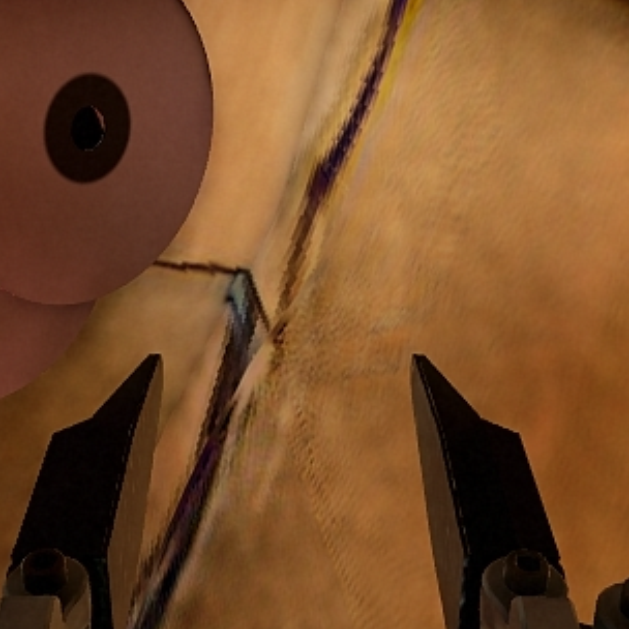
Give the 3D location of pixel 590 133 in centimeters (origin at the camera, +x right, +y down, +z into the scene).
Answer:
(8.5, -5.6, 33.1)

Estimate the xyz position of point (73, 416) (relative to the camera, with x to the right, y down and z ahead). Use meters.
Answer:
(-0.093, 0.039, 0.421)

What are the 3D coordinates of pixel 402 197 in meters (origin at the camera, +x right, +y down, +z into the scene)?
(0.032, -0.043, 0.398)

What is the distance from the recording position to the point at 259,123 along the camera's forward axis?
1.378 ft

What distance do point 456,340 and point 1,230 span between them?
15.2cm

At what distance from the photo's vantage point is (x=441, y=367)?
1.201 feet

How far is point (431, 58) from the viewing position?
38.9cm

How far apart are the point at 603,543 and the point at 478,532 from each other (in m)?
0.191

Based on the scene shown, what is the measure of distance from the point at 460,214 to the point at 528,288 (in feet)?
0.136

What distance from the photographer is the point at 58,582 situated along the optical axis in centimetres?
13.0

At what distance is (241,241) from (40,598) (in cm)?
32.5

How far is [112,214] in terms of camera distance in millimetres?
373

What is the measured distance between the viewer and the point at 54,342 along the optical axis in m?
0.367

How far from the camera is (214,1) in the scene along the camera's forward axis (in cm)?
38.4

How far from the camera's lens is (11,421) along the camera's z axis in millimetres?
404

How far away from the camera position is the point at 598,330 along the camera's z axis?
32.3 cm
